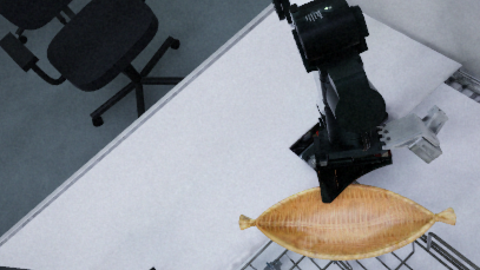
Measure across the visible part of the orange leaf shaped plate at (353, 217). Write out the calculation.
Actual span ≈ 29.2 cm
Opposite edges: (238, 222), (456, 222)
Span in the image = 456 - 238 = 218 px
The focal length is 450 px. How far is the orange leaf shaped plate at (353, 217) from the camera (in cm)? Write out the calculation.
Distance from the camera = focal length · actual span / span in the image = 450 · 29.2 / 218 = 60.3 cm
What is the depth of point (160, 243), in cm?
104.2
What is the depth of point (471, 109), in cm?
93.1
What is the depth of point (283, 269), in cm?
91.1
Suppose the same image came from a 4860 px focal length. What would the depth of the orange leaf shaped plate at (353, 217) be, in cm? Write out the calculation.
Distance from the camera = focal length · actual span / span in the image = 4860 · 29.2 / 218 = 651.0 cm
